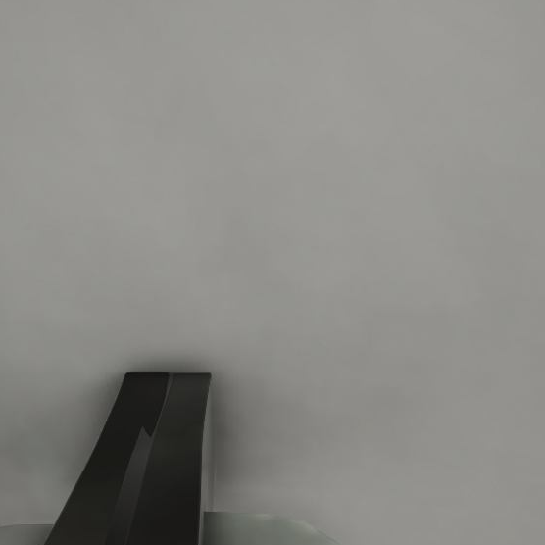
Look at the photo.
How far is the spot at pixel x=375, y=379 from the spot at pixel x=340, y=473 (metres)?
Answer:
0.018
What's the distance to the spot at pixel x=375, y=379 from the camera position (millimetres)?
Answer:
74
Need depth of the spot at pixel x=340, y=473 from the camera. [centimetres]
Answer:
8.2
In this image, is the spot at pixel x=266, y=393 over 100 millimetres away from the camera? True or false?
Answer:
False
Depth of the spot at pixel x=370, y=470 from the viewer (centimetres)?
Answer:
8.2
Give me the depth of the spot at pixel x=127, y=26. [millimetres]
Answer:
52
